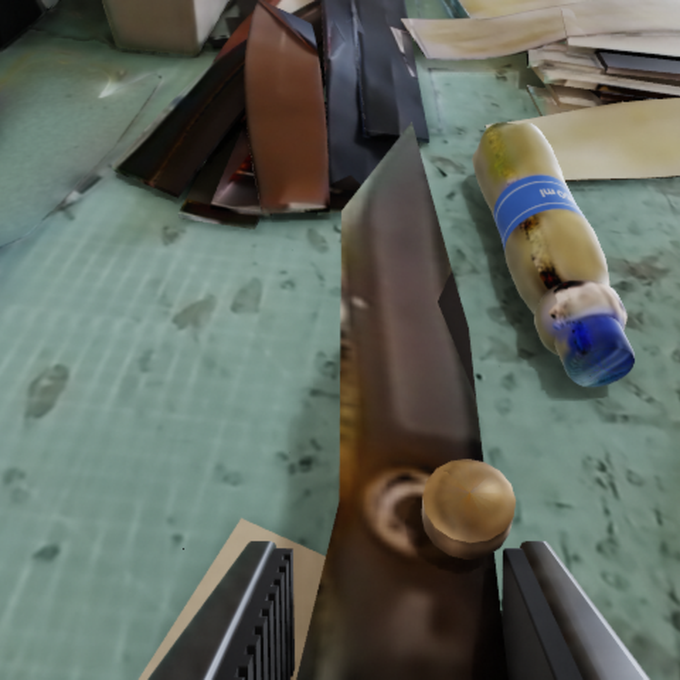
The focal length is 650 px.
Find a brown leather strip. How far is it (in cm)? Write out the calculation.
Pixel: (285, 72)
Edge pixels: (245, 109), (324, 104)
Size in the image = √((324 − 245)² + (109 − 104)²) = 79 px
Real size ≈ 5.1 cm
Distance from the camera = focal length × real size ÷ size in the image = 650 × 5.1 ÷ 79 = 42.0 cm
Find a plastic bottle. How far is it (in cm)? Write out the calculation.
Pixel: (556, 288)
Edge pixels: (504, 248), (583, 216)
Size in the image = √((583 − 504)² + (248 − 216)²) = 85 px
Real size ≈ 4.2 cm
Distance from the camera = focal length × real size ÷ size in the image = 650 × 4.2 ÷ 85 = 32.1 cm
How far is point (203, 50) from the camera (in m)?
0.51
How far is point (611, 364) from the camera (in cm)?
28.5
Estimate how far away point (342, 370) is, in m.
0.14
